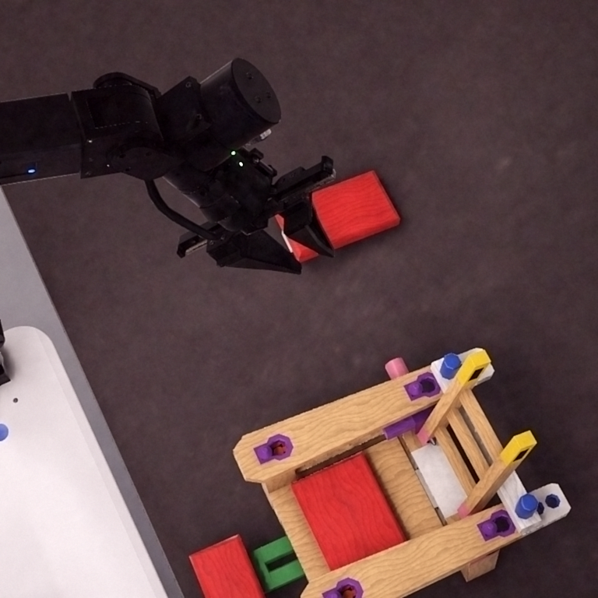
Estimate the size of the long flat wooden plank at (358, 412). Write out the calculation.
Physical size ≈ 20.1 cm
Opposite edges: (239, 466), (436, 378)
Apparent size = √((436 − 239)² + (466 − 378)²) = 216 px
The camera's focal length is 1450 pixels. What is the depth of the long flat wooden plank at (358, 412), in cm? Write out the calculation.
Depth = focal length × physical size ÷ apparent size = 1450 × 20.1 ÷ 216 = 134.9 cm
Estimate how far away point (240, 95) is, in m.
1.147
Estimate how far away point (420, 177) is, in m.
1.549
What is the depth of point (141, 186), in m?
1.566
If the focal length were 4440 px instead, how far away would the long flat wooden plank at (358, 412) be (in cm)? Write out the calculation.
Depth = focal length × physical size ÷ apparent size = 4440 × 20.1 ÷ 216 = 413.2 cm
